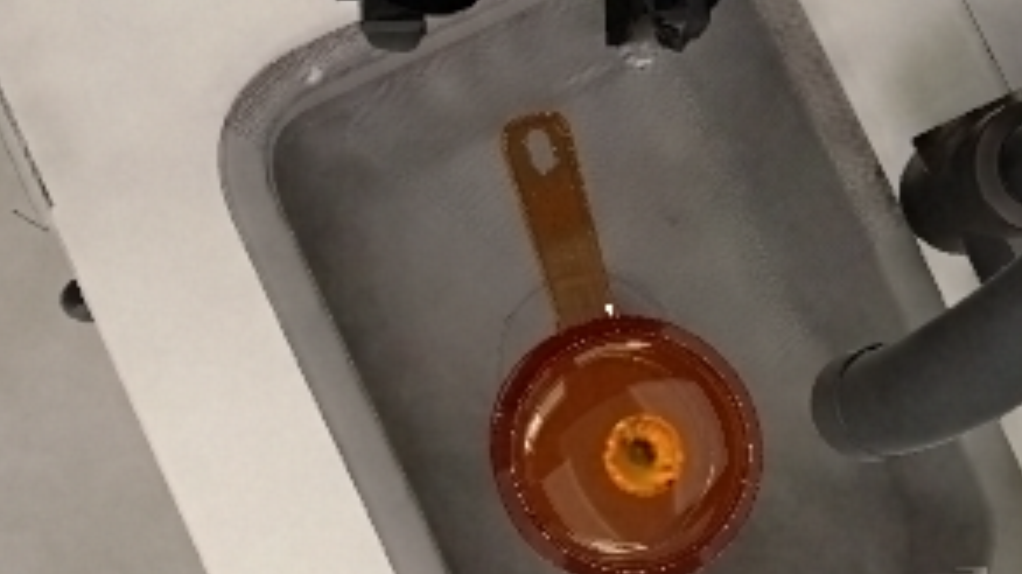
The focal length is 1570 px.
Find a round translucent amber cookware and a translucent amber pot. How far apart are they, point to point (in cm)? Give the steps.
Round translucent amber cookware: pixel (621, 453), depth ≈ 47.5 cm
Translucent amber pot: pixel (572, 295), depth ≈ 49.9 cm
Gap in the image plane ≈ 4.9 cm
Depth gap = 49.9 - 47.5 = 2.4 cm
Distance = √(gap in the image plane² + depth gap²) = √(4.9² + 2.4²) = 5.5 cm
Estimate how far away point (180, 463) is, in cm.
45.4
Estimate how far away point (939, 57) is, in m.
0.471
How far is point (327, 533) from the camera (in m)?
0.453
